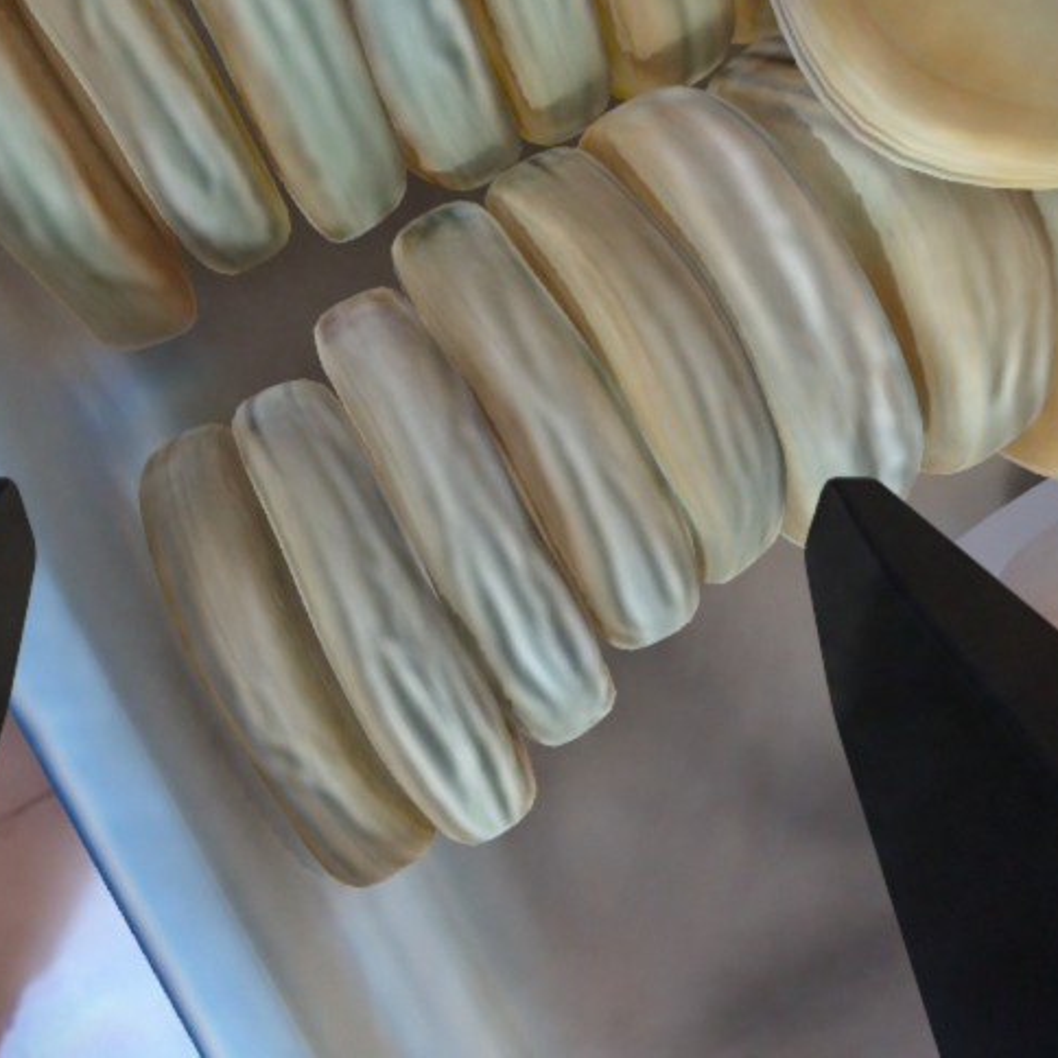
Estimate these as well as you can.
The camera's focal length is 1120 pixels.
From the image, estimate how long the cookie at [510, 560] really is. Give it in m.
Approximately 0.096m
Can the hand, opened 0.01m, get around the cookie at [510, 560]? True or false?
False
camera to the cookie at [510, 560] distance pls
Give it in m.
Approximately 0.195m
